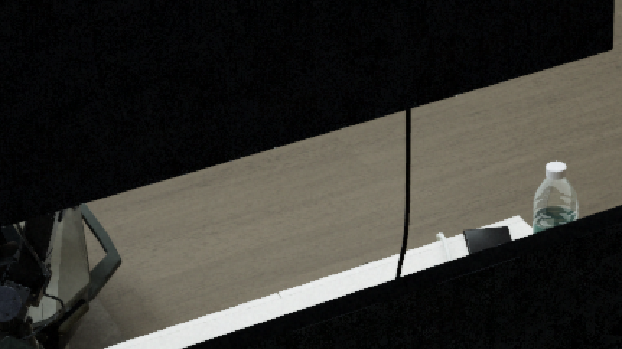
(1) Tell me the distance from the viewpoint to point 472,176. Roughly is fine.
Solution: 3.9 m
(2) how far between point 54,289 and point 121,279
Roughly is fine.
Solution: 0.5 m
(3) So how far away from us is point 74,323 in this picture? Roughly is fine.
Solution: 3.1 m
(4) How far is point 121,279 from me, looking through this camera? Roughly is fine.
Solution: 3.7 m
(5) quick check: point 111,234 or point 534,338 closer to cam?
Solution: Point 534,338
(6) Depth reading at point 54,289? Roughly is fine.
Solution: 3.2 m
